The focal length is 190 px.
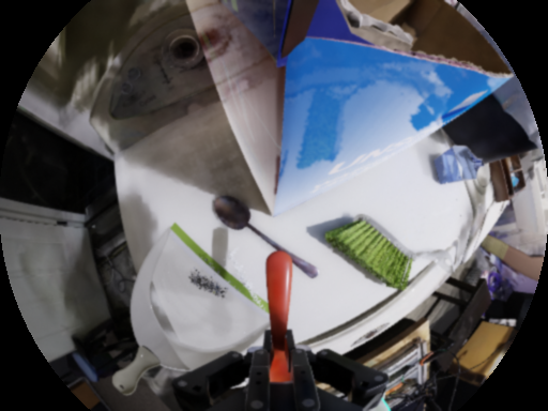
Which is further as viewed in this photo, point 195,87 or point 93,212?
point 93,212

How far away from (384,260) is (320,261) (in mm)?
90

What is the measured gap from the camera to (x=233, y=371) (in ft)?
0.321

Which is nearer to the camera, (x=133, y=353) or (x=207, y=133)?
(x=207, y=133)

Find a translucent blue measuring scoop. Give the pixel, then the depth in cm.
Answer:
(467, 168), 23.7 cm

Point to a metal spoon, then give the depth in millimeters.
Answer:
(232,207), 259 millimeters

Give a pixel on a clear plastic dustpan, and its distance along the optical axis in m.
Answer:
(178, 272), 0.245 m

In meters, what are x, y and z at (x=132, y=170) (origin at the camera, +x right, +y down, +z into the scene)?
(-0.253, -0.062, 0.269)

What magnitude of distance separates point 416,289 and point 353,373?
0.295 m

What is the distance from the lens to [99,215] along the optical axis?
3.300 feet

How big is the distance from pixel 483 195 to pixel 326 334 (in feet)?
1.635

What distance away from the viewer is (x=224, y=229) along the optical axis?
0.257 metres

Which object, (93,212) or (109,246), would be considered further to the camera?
(109,246)

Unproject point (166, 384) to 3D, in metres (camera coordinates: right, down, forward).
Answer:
(-0.940, 1.566, 0.924)

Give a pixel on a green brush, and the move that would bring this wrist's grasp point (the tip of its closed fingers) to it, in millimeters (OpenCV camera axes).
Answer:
(375,247), offset (129, -73, 68)

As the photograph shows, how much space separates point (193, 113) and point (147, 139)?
0.099 meters

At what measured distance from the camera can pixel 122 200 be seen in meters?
0.259

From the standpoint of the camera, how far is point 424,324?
13.69 inches

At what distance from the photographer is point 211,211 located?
261 mm

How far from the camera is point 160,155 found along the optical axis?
0.273m

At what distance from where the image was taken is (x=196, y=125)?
0.281 metres
